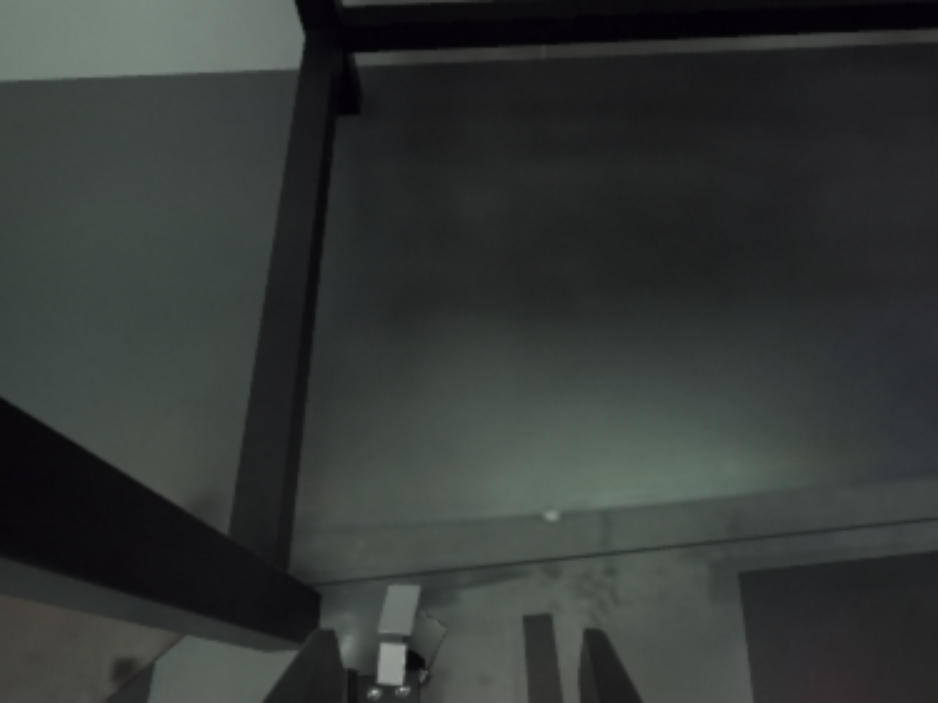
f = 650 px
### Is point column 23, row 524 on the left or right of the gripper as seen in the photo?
Left.

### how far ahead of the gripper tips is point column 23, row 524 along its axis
3.9 inches.

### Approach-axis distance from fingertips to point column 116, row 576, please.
4.9 inches.

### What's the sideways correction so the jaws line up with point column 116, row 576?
6.4 inches left.

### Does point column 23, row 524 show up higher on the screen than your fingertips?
Yes.

